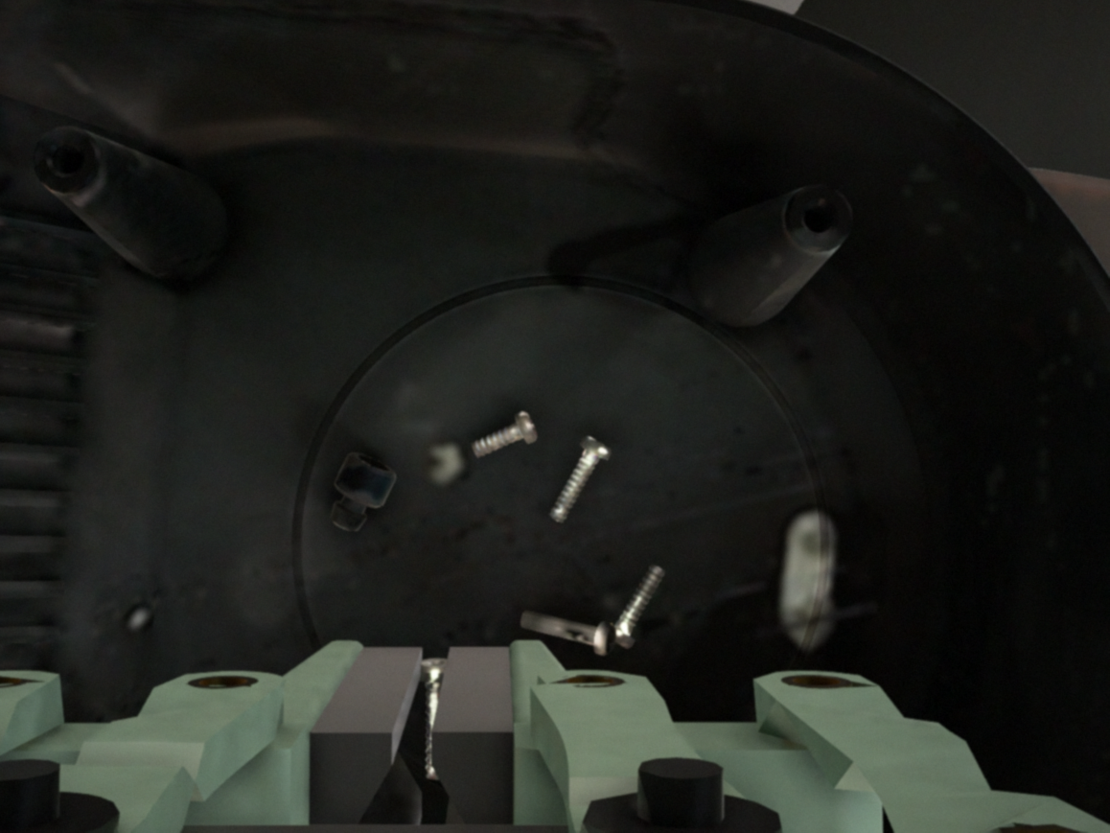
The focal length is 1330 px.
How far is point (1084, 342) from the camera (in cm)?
17.1
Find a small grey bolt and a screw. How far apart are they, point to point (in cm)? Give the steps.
Small grey bolt: pixel (551, 625), depth ≈ 21.4 cm
Screw: pixel (523, 427), depth ≈ 21.6 cm
Gap across the image ≈ 3.2 cm
Depth gap = 21.6 − 21.4 = 0.2 cm
Total distance = √(gap across the image² + depth gap²) = √(3.2² + 0.2²) = 3.2 cm
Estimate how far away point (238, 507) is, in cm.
22.2
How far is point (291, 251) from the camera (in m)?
0.224
